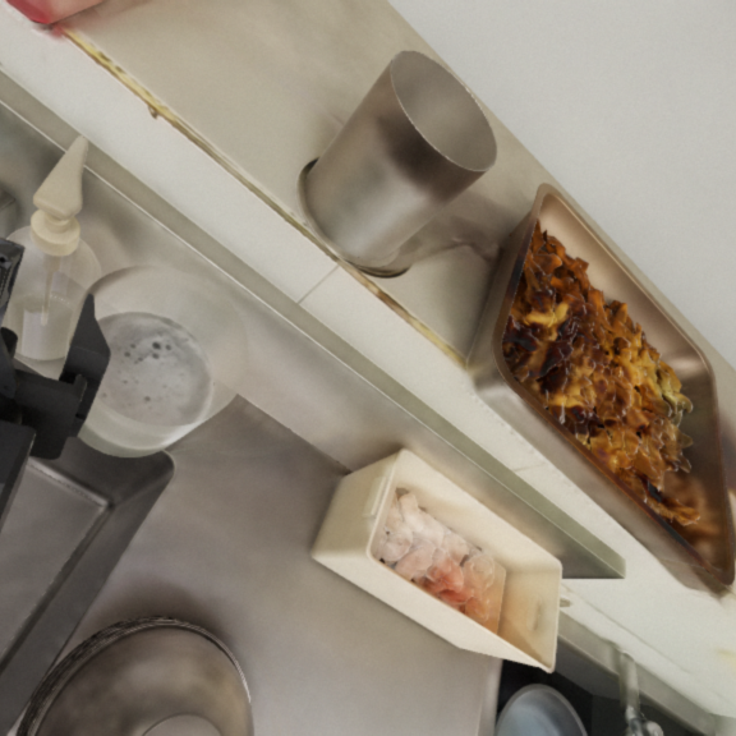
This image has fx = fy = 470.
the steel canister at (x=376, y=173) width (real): 3.7 inches
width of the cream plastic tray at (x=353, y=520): 6.4 inches
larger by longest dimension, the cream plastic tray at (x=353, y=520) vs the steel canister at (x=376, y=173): the cream plastic tray
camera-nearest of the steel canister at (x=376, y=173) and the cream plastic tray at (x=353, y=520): the steel canister
